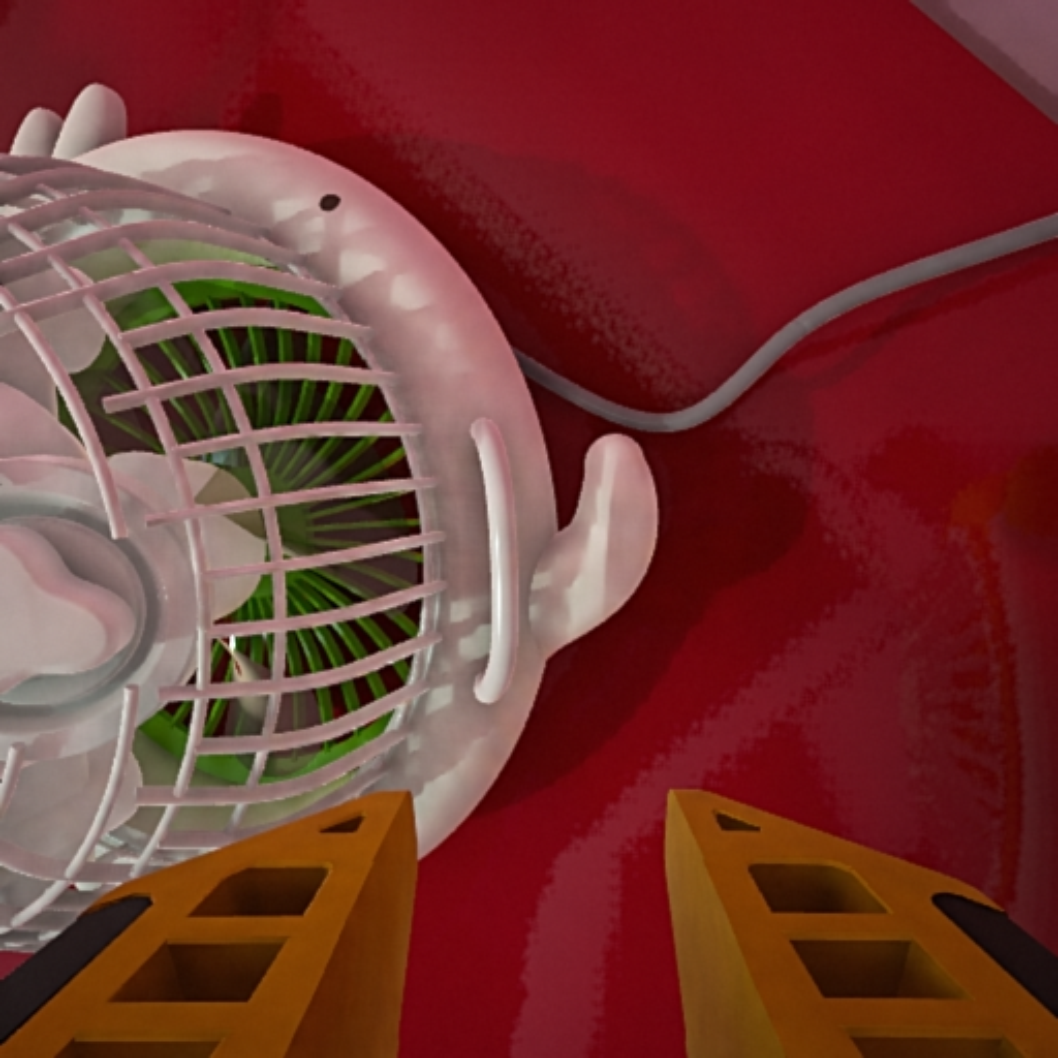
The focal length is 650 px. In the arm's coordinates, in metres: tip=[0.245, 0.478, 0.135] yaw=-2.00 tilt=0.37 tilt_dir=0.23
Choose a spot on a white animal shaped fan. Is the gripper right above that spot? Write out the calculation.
White animal shaped fan: at (114, 594)
Where the gripper would land: (633, 607)
Error right in the image ~ -0.081 m
Error up in the image ~ 0.027 m
Image right, in the arm's axes = (cos(yaw), sin(yaw)) = (cos(-2.00), sin(-2.00)) = (-0.416, -0.909)
Image up, in the arm's axes = (-sin(yaw), cos(yaw)) = (0.909, -0.416)
Move = error right * image right + error up * image up = -0.081 * (-0.416, -0.909) + 0.027 * (0.909, -0.416) = (0.058, 0.062) m
Target = tip + move = (0.245, 0.478) + (0.058, 0.062) = (0.303, 0.540) m
Length of the move = sqrt(0.058**2 + 0.062**2) = 0.085 m
Lined up (within 0.02 m)? 0.085 >= 0.02, so no
